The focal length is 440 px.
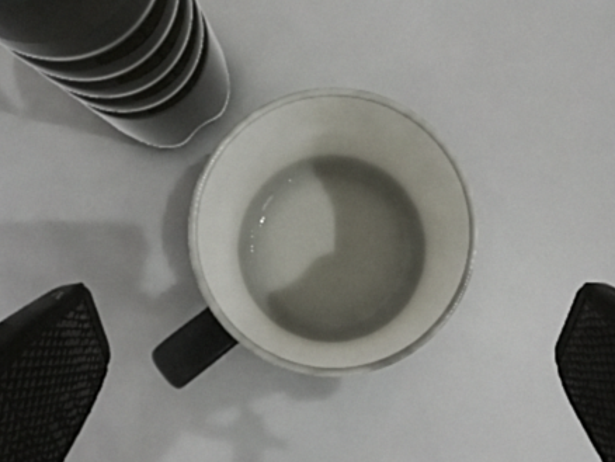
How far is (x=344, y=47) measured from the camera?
0.737 ft

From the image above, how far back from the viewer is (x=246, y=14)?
0.229 meters

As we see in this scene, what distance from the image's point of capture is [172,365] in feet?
0.445

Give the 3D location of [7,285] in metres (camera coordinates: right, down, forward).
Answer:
(-0.146, 0.028, 0.220)

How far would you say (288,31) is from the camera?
227 millimetres

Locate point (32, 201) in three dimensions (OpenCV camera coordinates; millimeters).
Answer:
(-134, -13, 224)

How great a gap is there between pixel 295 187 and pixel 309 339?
7.2 centimetres

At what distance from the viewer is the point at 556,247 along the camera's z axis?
208 mm

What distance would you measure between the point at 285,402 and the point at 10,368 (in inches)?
6.08

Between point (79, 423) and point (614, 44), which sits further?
point (614, 44)

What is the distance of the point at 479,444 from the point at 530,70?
18.5cm

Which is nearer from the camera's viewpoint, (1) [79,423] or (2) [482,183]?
(1) [79,423]

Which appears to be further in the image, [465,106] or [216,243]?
[465,106]

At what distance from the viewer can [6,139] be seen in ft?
0.749

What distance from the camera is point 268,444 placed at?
205 mm

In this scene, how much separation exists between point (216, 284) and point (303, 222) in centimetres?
7.8

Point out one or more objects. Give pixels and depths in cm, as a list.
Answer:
- black mug (350,238): 20.8 cm

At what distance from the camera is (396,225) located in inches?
8.18
